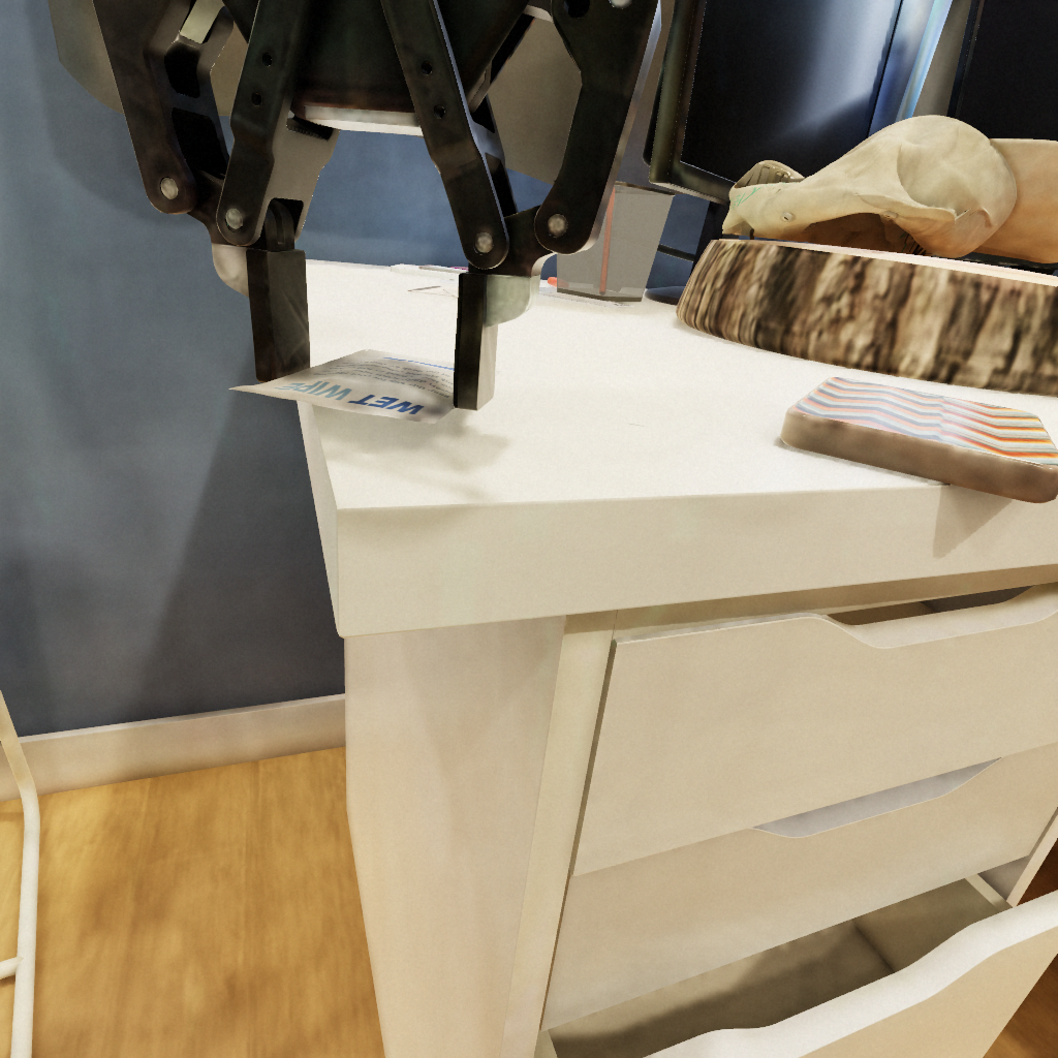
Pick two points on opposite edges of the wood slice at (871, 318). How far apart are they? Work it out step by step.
Real size ~ 7.5 cm
Edges: (864, 370), (881, 251)
Size in the image = sqrt((881 - 864)**2 + (370 - 251)**2) = 120 px
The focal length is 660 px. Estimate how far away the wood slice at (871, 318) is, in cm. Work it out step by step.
Depth = focal length * real size / size in the image = 660 * 7.5 / 120 = 41.2 cm
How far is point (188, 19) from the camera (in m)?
0.169
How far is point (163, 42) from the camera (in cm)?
16.8
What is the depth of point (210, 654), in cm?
96.8
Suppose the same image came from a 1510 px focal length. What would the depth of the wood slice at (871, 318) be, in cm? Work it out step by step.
Depth = focal length * real size / size in the image = 1510 * 7.5 / 120 = 94.4 cm
